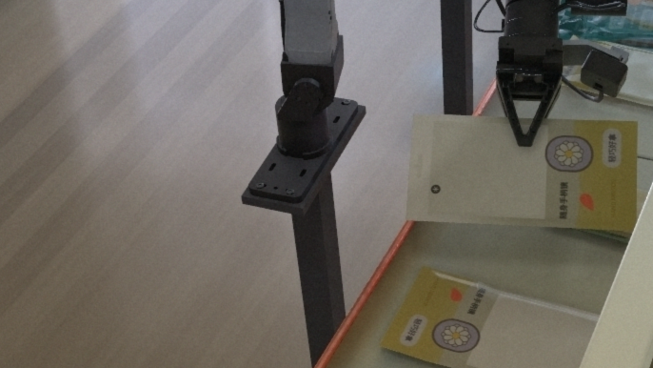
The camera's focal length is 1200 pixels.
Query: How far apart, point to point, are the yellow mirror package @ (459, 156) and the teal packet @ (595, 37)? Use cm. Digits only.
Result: 47
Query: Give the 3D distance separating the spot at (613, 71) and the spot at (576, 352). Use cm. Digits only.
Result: 28
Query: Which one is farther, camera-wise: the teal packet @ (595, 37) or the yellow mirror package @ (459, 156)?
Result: teal packet
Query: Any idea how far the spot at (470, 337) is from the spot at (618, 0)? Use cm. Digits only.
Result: 38
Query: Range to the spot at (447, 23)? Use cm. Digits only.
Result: 203
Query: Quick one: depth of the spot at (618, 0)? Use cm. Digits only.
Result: 125
